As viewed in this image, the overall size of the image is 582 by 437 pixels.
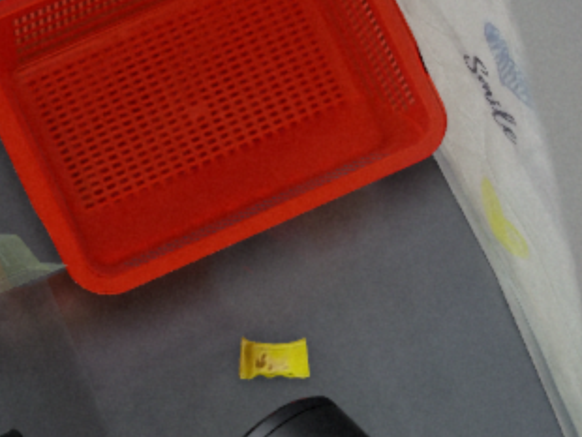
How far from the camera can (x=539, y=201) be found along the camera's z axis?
9.791 feet

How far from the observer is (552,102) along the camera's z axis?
2830 mm

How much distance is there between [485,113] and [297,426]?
22.94 inches

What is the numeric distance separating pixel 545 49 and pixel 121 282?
0.435 meters

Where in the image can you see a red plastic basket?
(233, 59)

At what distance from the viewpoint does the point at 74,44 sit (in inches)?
124.05

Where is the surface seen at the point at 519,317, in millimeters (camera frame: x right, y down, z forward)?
(191, 83, 3182)

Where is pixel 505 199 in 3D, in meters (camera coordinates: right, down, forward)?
(0.174, -0.015, 3.073)

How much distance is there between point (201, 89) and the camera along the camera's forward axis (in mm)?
3161

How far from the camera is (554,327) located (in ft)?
10.142

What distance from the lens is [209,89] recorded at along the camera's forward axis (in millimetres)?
3162

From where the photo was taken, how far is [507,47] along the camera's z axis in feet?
9.427

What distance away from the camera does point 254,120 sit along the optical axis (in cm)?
316.0

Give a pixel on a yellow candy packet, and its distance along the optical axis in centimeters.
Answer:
(291, 362), 311.9 centimeters
